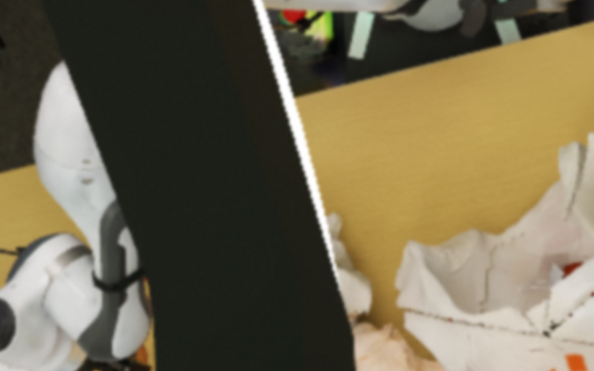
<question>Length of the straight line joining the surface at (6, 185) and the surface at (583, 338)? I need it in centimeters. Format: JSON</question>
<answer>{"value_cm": 96}</answer>
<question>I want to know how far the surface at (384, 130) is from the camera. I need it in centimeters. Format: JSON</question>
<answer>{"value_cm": 443}</answer>
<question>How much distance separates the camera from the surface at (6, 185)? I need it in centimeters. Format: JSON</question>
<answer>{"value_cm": 470}</answer>
